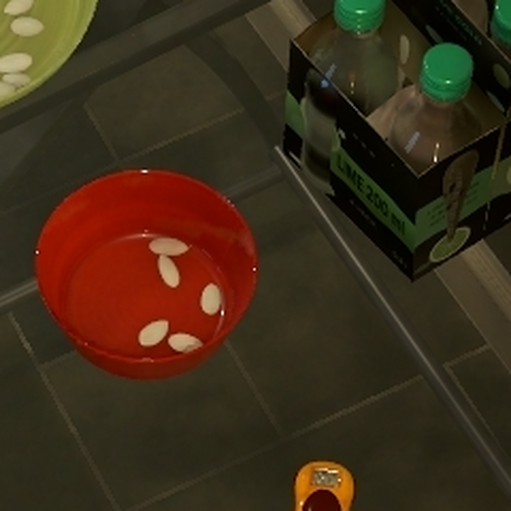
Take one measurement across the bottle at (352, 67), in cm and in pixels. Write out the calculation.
Physical size ≈ 3.8 cm
Opposite edges: (334, 84), (385, 37)
Apparent size = √((385 - 334)² + (84 - 37)²) = 69 px
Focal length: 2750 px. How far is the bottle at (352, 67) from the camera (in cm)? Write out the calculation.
Depth = focal length × physical size / apparent size = 2750 × 3.8 / 69 = 151.4 cm
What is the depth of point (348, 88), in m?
1.452
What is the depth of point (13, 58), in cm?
159.9
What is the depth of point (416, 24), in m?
1.460
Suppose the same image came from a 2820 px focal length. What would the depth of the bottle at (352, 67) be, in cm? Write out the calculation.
Depth = focal length × physical size / apparent size = 2820 × 3.8 / 69 = 155.3 cm
